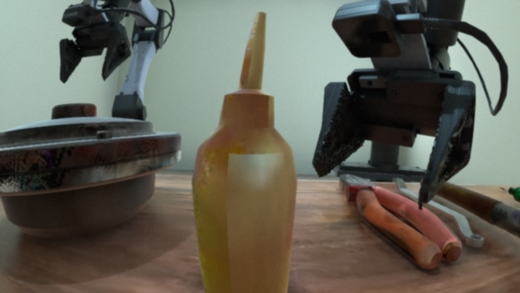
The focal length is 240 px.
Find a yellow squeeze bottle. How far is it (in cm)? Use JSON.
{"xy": [236, 216], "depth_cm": 6.5}
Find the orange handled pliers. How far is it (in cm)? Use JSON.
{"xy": [405, 240], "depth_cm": 13.0}
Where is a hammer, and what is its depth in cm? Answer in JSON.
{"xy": [517, 220], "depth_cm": 12.0}
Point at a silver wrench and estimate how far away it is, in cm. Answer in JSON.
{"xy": [470, 239], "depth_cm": 13.5}
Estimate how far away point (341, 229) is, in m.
0.179
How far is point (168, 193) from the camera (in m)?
0.247
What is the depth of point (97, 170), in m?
0.098
